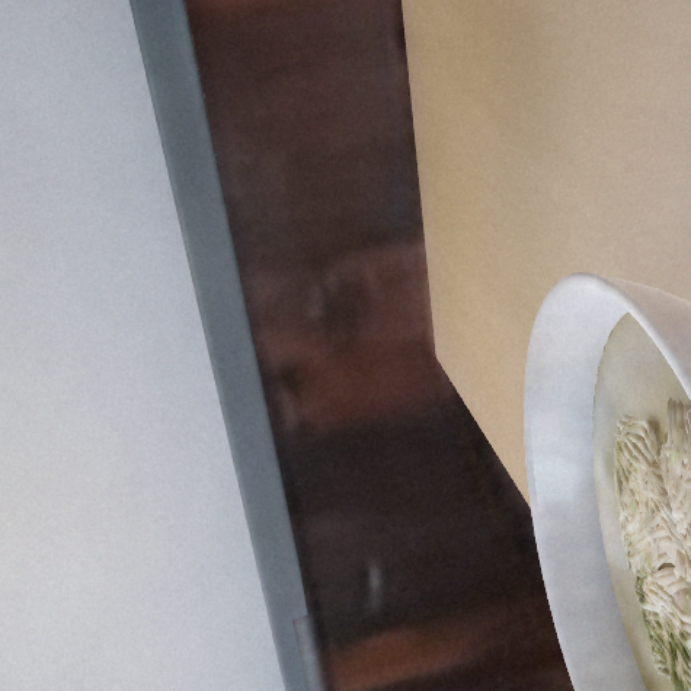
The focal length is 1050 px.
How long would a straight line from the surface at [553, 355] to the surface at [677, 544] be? 9.0 centimetres.
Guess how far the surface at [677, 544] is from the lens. 33.1 centimetres.
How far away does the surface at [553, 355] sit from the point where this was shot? 39.0 centimetres.
